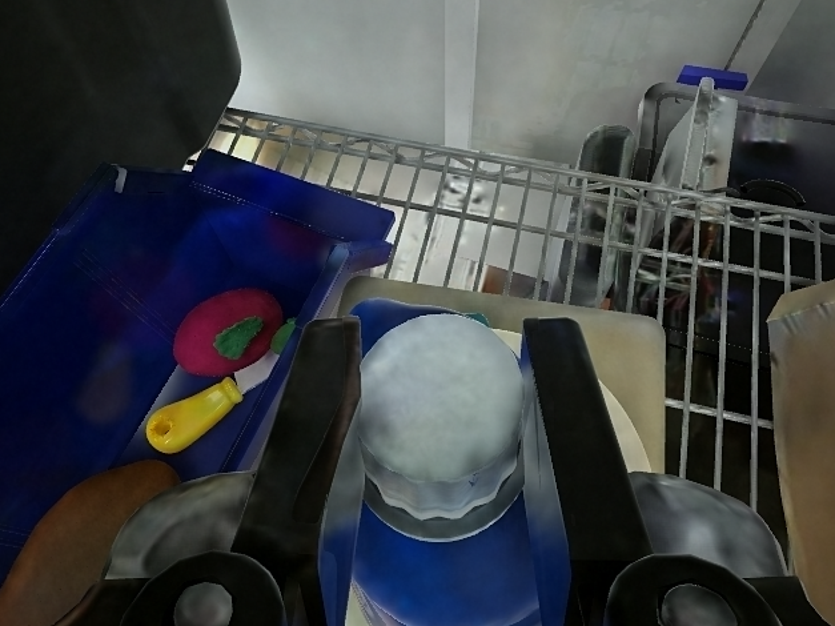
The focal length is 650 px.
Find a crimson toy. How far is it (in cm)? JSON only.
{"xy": [231, 348], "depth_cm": 35.2}
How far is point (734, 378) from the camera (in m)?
0.76
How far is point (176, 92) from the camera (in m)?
0.42
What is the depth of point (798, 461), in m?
0.36
